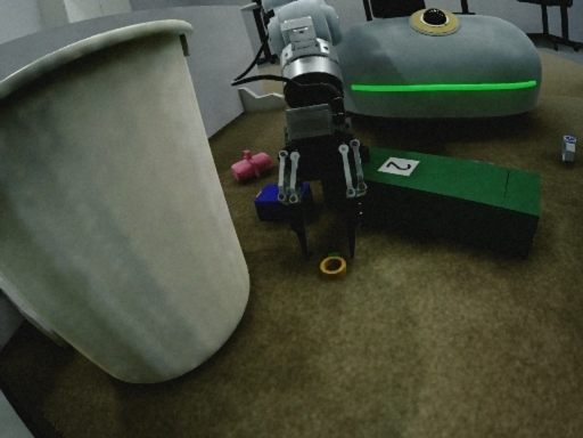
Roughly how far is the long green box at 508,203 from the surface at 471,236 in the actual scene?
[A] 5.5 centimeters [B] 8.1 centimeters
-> A
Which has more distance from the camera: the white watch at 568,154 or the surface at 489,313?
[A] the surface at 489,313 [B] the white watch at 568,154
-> B
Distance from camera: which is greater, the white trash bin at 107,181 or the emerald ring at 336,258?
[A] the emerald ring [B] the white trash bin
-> A
